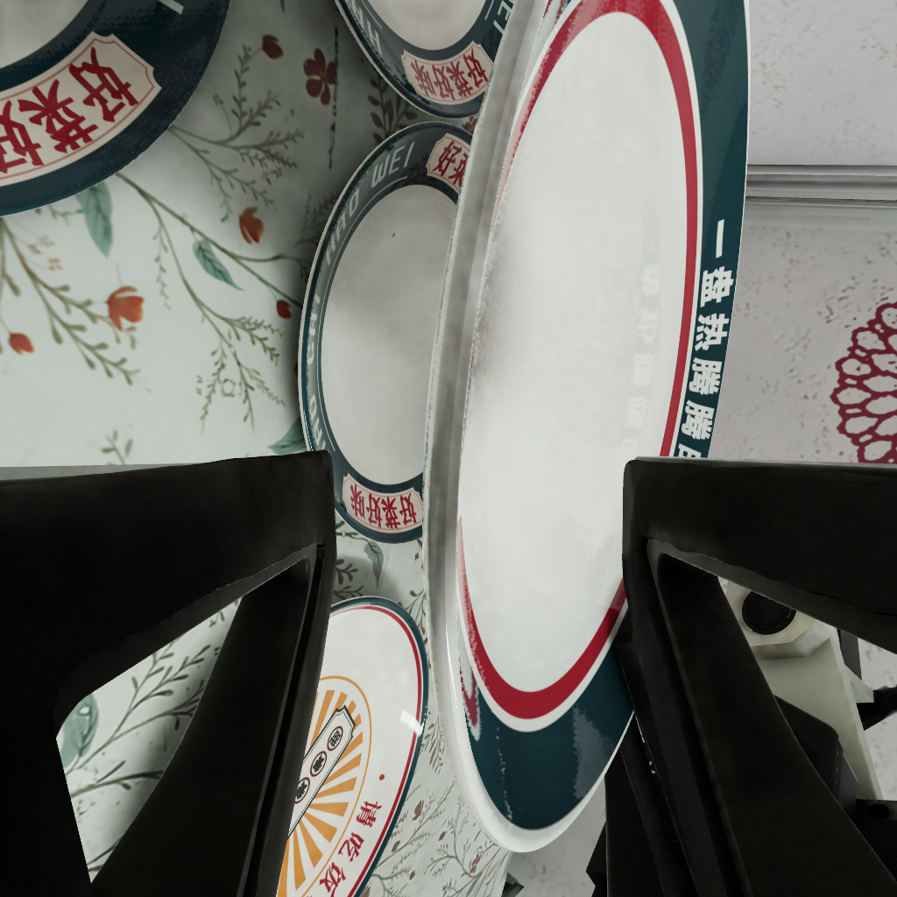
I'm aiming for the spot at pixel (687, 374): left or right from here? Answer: That's right.
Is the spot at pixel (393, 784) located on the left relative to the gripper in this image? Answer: yes
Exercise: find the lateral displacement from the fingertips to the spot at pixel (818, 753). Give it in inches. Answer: Probably 3.9 in to the right.
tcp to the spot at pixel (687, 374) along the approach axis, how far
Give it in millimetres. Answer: 125 mm more.
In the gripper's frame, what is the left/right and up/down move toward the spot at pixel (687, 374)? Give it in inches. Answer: It's 2.7 in to the right and 0.7 in down in the gripper's frame.
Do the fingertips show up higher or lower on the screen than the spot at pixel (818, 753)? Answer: In the image, the fingertips appear higher than the spot at pixel (818, 753).
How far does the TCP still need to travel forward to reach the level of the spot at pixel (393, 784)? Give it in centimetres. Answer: Still 19.2 cm.
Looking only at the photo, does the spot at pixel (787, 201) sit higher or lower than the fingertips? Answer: In the photo, the spot at pixel (787, 201) appears higher than the fingertips.
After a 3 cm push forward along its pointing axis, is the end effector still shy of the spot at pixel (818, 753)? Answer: yes
